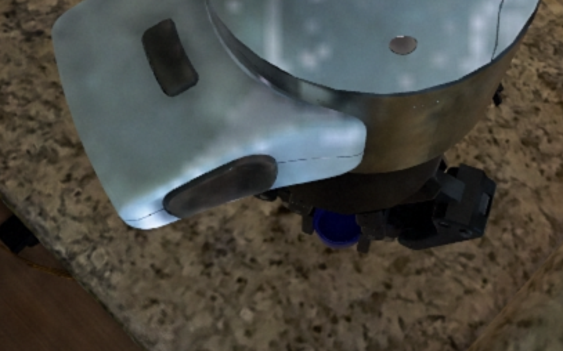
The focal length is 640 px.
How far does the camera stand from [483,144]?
46.0 centimetres

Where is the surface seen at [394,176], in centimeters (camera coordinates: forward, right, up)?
(20.9, 3.8, 0.0)

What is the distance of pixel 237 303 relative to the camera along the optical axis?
0.422m

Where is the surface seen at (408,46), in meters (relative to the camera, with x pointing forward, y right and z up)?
(0.135, 0.027, 0.027)

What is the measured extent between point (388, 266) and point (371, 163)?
10.26 inches

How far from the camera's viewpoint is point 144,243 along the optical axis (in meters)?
0.440

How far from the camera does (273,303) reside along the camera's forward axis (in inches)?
16.58

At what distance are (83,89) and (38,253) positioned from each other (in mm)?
1241

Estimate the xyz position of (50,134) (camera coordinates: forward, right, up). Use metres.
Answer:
(0.474, -0.162, 0.028)

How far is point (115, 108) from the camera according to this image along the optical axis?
0.560 ft

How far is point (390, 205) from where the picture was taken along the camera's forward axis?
0.776ft

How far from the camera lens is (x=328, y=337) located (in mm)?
411

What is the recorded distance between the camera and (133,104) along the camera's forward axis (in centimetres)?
16.9

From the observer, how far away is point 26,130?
47.6cm

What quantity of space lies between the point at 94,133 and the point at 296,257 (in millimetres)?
276

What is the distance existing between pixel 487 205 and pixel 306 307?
0.177 meters

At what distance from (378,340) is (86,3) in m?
0.297

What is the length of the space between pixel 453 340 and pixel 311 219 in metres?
0.144
